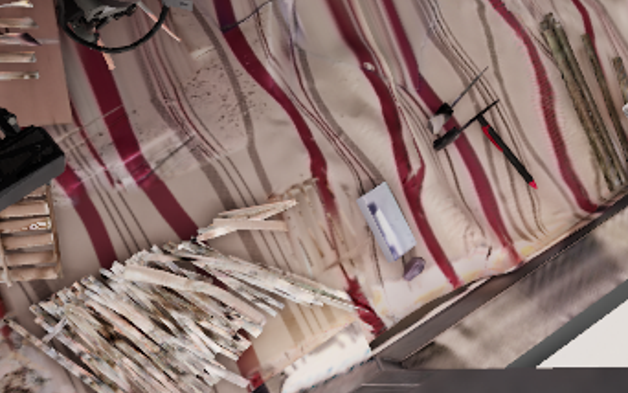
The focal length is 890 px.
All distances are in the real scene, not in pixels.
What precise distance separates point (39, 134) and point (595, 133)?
3.134 feet

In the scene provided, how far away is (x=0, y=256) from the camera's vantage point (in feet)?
3.05

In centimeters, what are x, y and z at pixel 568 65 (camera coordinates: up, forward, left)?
(20.0, 134.9, -38.8)

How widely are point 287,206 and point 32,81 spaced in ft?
1.09

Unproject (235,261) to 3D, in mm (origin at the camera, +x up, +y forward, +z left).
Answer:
(-76, 1047, 92)

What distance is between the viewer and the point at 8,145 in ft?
2.02

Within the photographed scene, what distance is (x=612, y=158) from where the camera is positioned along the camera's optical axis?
4.454 ft

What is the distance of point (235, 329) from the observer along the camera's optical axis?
1026mm

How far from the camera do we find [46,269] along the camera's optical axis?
953mm

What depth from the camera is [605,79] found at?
139.1 cm

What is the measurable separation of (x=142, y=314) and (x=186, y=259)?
0.08 metres

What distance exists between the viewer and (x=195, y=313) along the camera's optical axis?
1007 mm

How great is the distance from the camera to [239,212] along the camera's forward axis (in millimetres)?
1054

